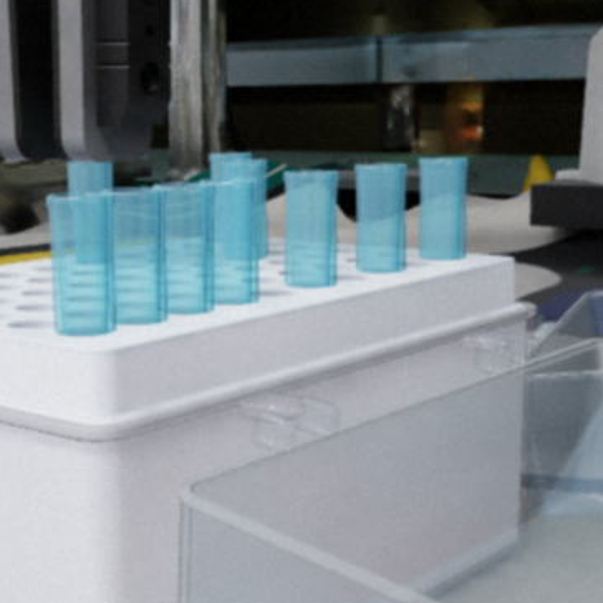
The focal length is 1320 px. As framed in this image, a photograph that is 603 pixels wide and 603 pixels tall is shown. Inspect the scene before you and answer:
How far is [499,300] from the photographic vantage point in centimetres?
25.2

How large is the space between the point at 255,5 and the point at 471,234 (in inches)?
56.16

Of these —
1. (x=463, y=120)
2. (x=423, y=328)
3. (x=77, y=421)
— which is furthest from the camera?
(x=463, y=120)

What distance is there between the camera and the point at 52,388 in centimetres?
17.5

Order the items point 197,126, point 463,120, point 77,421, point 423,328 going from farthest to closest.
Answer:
1. point 463,120
2. point 197,126
3. point 423,328
4. point 77,421

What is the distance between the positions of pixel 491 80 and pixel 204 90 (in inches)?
39.03

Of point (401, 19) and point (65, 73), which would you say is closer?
point (65, 73)

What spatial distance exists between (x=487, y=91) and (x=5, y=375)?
177.1cm

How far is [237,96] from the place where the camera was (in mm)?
2145

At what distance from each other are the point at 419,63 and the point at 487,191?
65.8cm

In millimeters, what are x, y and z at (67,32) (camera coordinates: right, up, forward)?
(-41, 48, 232)

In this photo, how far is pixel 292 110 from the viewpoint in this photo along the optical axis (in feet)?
6.852

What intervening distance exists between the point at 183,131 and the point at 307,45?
1103 mm

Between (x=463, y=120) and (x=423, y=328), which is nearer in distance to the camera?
(x=423, y=328)

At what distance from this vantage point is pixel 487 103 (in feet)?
6.236

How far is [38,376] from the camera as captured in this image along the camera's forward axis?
17.7 centimetres

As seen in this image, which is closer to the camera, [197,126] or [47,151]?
[47,151]

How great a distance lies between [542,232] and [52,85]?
51.1cm

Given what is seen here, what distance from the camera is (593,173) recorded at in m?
0.707

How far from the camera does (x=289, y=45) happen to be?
6.594 ft

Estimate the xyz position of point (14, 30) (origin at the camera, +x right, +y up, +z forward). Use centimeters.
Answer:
(-5.2, 4.9, 23.7)

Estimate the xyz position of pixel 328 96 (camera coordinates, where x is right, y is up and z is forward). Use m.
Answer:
(0.042, 0.316, 2.047)

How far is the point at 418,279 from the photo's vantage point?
0.752ft
